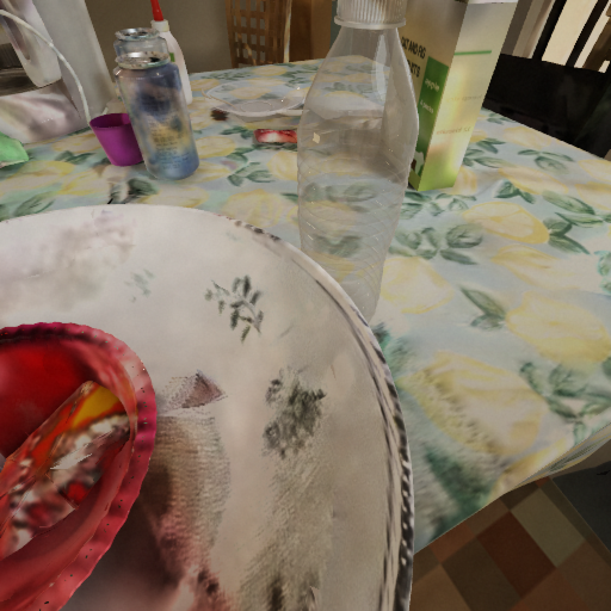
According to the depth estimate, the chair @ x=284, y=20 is 1564 mm from the camera.
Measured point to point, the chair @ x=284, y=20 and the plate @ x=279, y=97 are 1339 mm apart.
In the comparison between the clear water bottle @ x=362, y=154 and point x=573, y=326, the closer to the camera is the clear water bottle @ x=362, y=154.
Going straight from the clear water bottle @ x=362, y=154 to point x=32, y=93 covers 568 mm.
